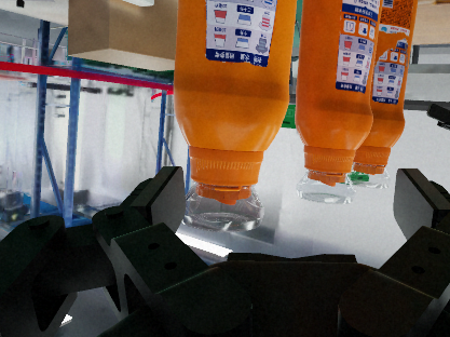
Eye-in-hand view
[request] Seen from my wrist camera, is the orange bottle @ [226, 94] above or below my line, and how far?
Options: up: 2.0 centimeters | down: 2.0 centimeters
[reply] up: 2.0 centimeters
[request] How far to the side of the end effector does the orange bottle @ [226, 94] lie?
Options: left: 4.0 centimeters | right: 4.0 centimeters
[reply] left: 4.0 centimeters
[request] Before approaching the surface at [210, 11], how far must I move horizontally and vertically to be lined up?
Options: right: 5.0 centimeters, then down: 7.2 centimeters | left: 5.0 centimeters, then up: 7.2 centimeters | left: 5.0 centimeters, then down: 7.2 centimeters | right: 5.0 centimeters, then up: 7.2 centimeters
[reply] left: 5.0 centimeters, then up: 7.2 centimeters
[request] From the hand camera, give the surface at [380, 34]'s vertical offset from the gripper centerline.
Options: down: 5.2 centimeters | up: 5.2 centimeters
[reply] up: 5.2 centimeters
[request] How much approach distance remains between the fingertips and the orange bottle @ [226, 94]?
Options: 9.5 centimeters | 19.5 centimeters
[reply] 9.5 centimeters
[request] What distance is the surface at [210, 11] from the camera at?
Options: 12.0 centimeters | 5.9 centimeters | 24.4 centimeters
[reply] 24.4 centimeters
